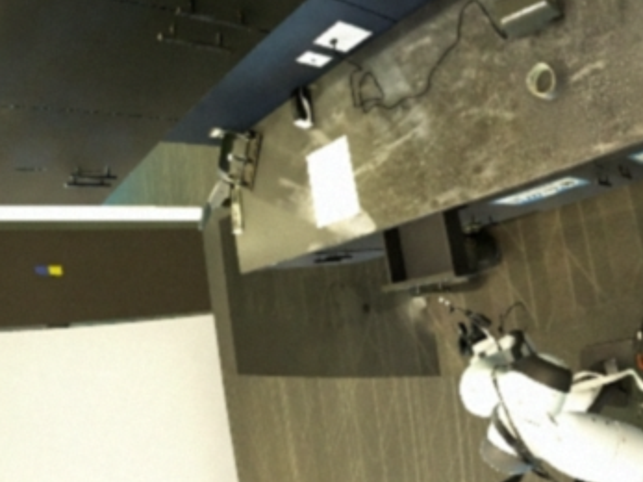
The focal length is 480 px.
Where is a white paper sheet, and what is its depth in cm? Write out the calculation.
Location: (325, 191)
Endpoints: (325, 146), (339, 220)
Size in pixels = √((339 - 325)² + (220 - 146)²) = 75 px
Real size ≈ 28.0 cm
Distance from the camera = focal length × real size / size in pixels = 480 × 28.0 / 75 = 179.2 cm
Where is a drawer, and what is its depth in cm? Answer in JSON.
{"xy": [438, 251], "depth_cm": 154.0}
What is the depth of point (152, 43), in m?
0.873
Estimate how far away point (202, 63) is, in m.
0.982
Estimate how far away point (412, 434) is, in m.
2.441
